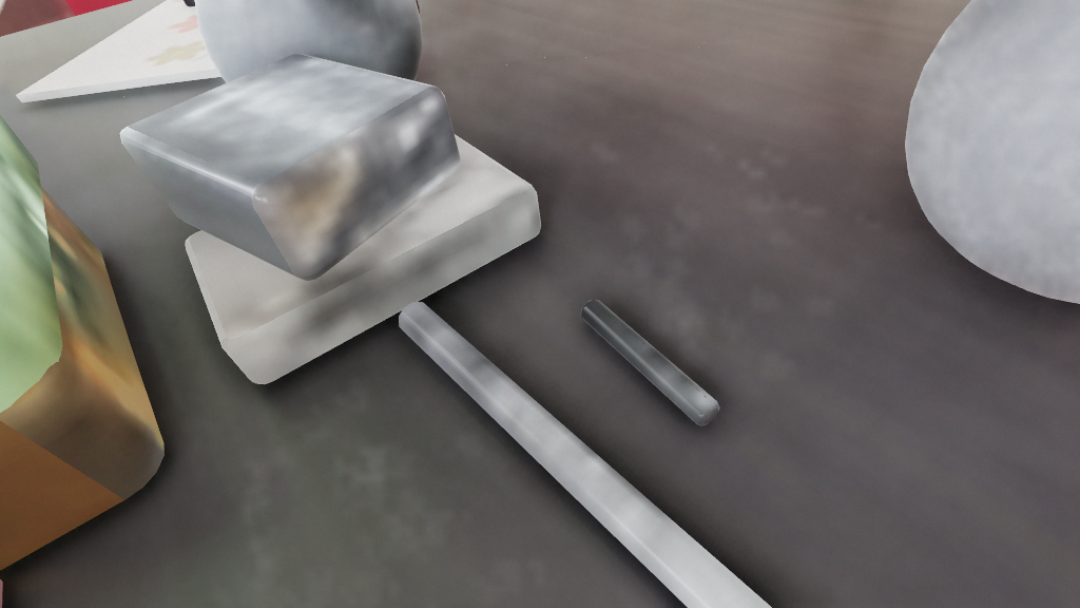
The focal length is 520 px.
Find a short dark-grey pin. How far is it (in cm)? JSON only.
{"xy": [601, 323], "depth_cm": 9.0}
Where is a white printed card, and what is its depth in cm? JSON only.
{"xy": [145, 52], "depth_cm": 23.0}
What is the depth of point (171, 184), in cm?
9.7
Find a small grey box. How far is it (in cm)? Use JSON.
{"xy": [343, 141], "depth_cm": 8.9}
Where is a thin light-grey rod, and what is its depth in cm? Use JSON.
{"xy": [521, 417], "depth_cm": 7.6}
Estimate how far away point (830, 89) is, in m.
0.147
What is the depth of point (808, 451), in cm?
7.4
